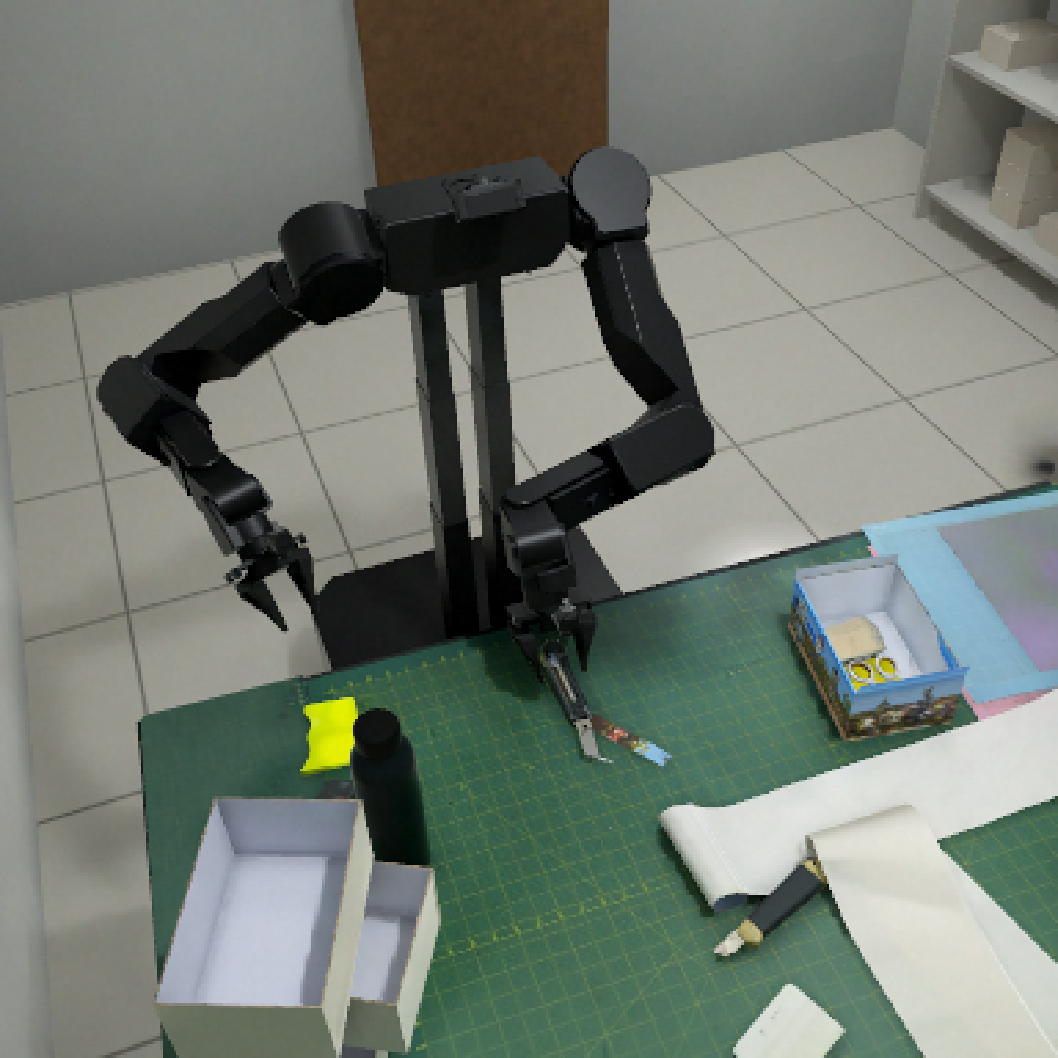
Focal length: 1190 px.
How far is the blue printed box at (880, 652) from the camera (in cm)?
153.4
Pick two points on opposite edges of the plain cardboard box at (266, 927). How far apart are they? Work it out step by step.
Physical span ~ 15.8 cm
Edges: (179, 913), (357, 943)
Span in pixels = sqrt((357 - 179)**2 + (943 - 913)**2) = 181 px
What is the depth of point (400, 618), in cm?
241.4
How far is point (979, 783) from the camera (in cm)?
143.9
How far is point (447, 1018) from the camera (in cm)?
123.9
